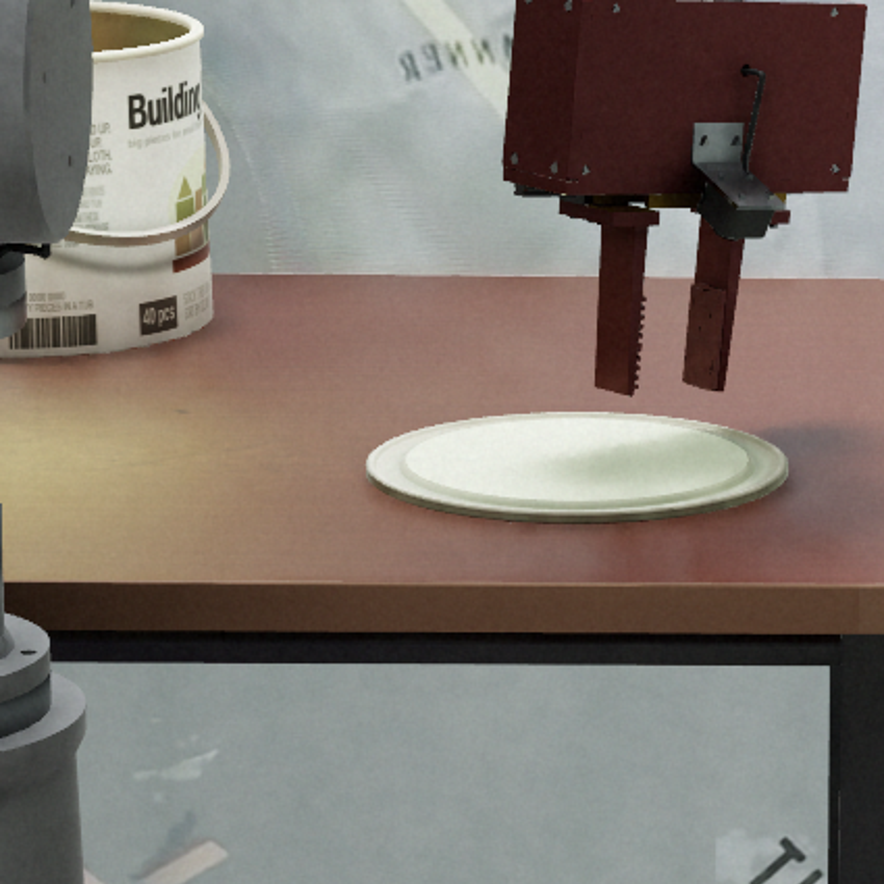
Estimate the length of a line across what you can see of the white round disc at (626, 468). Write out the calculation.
Physical span: about 18.0 cm
Edge pixels: (366, 468), (788, 468)
Span in pixels = 788 - 366 = 422 px
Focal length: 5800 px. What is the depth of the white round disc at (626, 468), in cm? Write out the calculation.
Distance from the camera = focal length * physical span / span in pixels = 5800 * 18.0 / 422 = 247.4 cm
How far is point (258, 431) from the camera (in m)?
2.549
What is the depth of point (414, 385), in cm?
263.7
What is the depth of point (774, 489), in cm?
245.2
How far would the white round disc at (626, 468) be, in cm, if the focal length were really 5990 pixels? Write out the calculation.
Distance from the camera = focal length * physical span / span in pixels = 5990 * 18.0 / 422 = 255.5 cm
